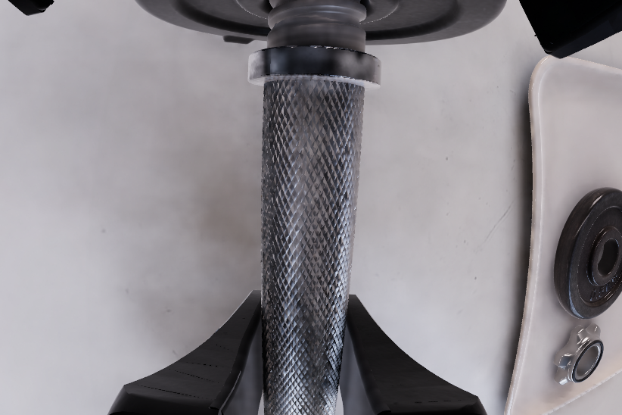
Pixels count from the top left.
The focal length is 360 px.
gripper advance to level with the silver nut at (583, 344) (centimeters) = 5.2
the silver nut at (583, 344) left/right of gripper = right
